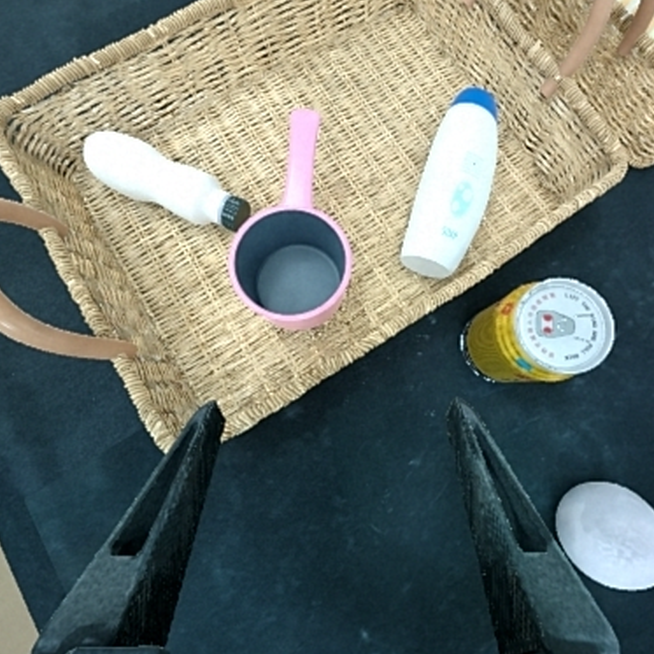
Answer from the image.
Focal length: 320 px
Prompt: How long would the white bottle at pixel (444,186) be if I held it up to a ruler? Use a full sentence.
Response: End to end, the white bottle at pixel (444,186) spans about 15.9 cm.

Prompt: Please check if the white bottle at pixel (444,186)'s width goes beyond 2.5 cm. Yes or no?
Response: Yes

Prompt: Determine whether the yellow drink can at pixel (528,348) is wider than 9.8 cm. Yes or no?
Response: No

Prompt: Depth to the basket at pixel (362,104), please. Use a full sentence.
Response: The camera sees the basket at pixel (362,104) at a depth of 30.3 cm.

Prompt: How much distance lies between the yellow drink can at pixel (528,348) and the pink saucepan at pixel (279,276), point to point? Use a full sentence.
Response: As the crow flies, the yellow drink can at pixel (528,348) to the pink saucepan at pixel (279,276) is 19.1 cm.

